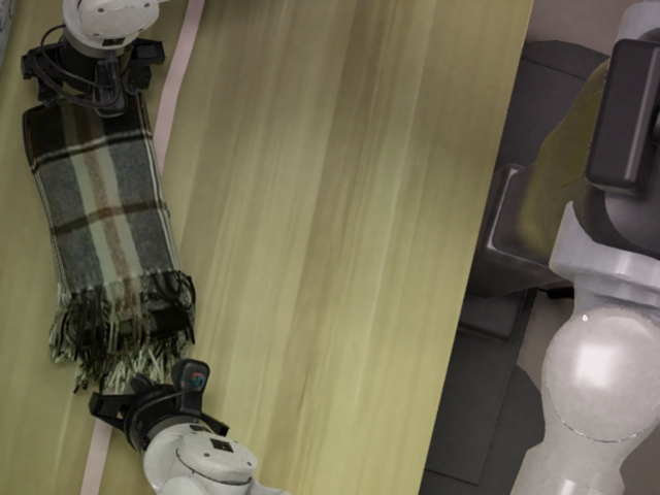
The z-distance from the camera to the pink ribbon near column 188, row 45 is 6 ft.
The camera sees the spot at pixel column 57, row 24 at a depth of 6 ft.
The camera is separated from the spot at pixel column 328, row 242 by 6 ft.
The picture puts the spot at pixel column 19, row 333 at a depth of 6 ft.
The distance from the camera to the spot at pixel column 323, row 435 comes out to 6 ft.
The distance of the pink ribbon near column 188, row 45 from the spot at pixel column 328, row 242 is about 1 ft.
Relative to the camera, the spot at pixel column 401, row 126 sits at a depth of 7 ft.
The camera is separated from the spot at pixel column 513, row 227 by 7 ft.
